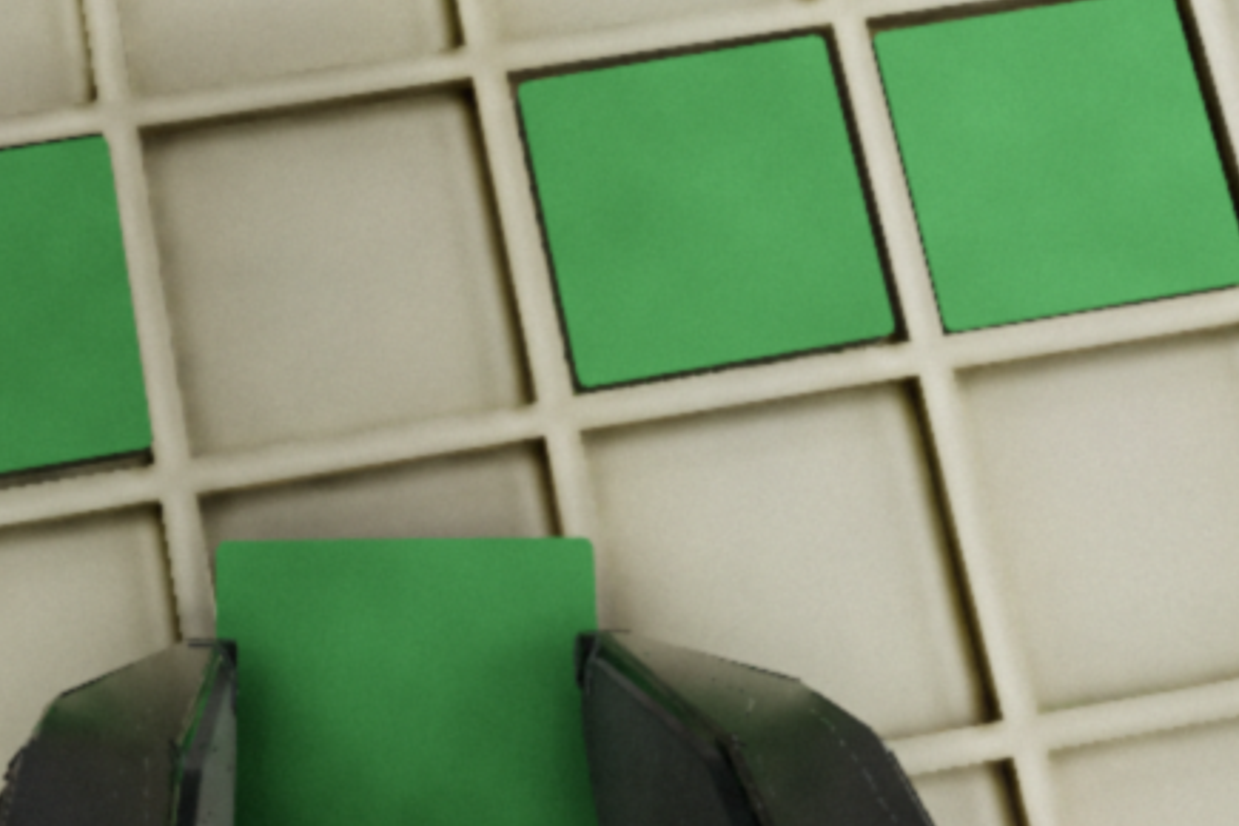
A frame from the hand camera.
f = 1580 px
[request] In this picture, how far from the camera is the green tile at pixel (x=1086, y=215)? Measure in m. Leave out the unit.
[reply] 0.12
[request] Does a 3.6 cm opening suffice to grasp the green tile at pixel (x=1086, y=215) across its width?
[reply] yep
